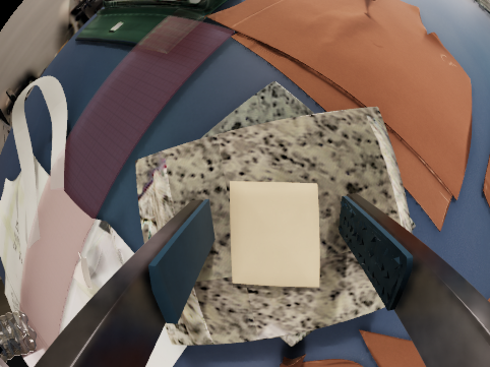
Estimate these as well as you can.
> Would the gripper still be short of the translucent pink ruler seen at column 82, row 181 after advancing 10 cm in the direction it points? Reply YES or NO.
NO
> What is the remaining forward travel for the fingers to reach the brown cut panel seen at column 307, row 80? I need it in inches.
3.5 in ahead.
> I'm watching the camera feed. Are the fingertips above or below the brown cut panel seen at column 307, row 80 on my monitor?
The fingertips appear below the brown cut panel seen at column 307, row 80 in the image.
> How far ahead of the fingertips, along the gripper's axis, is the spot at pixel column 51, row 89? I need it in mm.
About 72 mm along the axis.
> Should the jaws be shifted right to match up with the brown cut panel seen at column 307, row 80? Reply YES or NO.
YES
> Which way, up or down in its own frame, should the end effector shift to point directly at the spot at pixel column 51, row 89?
In the end effector's frame, pointing straight at the spot at pixel column 51, row 89 requires the gripper to move up.
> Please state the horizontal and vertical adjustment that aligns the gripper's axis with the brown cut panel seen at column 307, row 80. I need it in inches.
It's 1.1 in right and 3.3 in up in the gripper's frame.
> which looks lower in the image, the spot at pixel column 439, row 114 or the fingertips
In the image, the fingertips appear lower than the spot at pixel column 439, row 114.
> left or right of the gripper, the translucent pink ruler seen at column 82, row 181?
Left, that's it.
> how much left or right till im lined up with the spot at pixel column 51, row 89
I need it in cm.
Estimate: 24.5 cm left.
